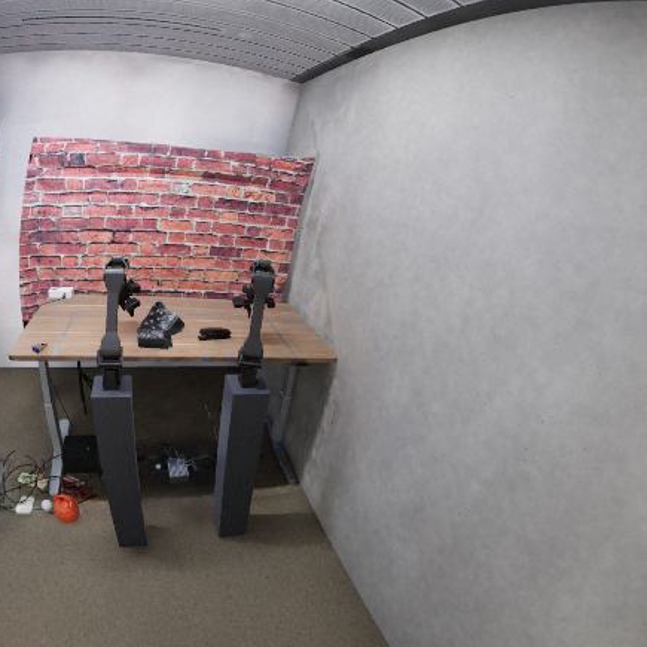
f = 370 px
distance from camera to the black bandana seen at (152, 326)? 1.58 metres
Find the distance between the black bandana seen at (152, 326) and pixel (469, 342). 1.33 metres
i need the depth for pixel (372, 430) 1.47 metres
How much distance separates the camera from pixel (469, 342)? 1.07 metres
Of the two, pixel (531, 597) and pixel (201, 134), which one is farther back? pixel (201, 134)
